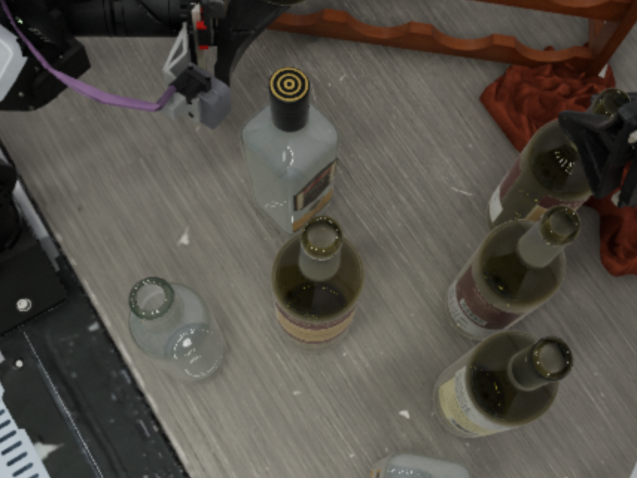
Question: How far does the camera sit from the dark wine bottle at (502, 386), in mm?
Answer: 591 millimetres

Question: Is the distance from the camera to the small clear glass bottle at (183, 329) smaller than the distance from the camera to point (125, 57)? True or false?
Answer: True

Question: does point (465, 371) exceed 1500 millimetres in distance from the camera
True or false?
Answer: False

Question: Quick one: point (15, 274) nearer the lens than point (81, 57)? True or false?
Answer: False

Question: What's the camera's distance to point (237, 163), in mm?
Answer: 865 millimetres

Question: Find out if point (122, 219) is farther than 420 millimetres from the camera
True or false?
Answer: True

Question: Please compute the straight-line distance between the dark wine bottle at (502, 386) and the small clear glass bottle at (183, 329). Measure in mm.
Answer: 237 millimetres

